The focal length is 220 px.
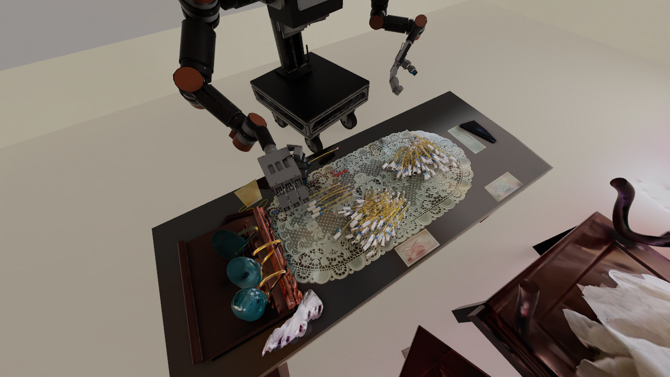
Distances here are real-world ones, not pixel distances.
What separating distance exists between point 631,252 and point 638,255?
1.9 centimetres

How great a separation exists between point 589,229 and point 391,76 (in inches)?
44.09

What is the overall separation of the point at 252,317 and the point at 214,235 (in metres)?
0.240

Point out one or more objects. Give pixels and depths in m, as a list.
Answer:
- teal cup (242, 273): 0.554 m
- black triangular wedge (483, 132): 0.952 m

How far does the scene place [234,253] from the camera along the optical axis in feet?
2.094

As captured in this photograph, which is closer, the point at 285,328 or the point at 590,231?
the point at 285,328

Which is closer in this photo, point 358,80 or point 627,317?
point 627,317

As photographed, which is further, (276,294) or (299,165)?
(299,165)

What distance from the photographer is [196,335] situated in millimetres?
546

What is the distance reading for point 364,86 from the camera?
1344mm

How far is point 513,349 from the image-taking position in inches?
26.12

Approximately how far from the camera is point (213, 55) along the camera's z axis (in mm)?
815

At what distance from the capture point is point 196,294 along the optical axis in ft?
2.018

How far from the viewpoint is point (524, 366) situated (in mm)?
644

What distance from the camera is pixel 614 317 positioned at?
641 mm

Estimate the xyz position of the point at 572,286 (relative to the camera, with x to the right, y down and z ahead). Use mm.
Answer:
(788, 326, 731)

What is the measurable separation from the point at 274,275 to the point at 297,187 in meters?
0.254

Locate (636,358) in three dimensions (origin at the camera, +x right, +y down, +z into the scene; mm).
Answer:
(796, 449, 582)
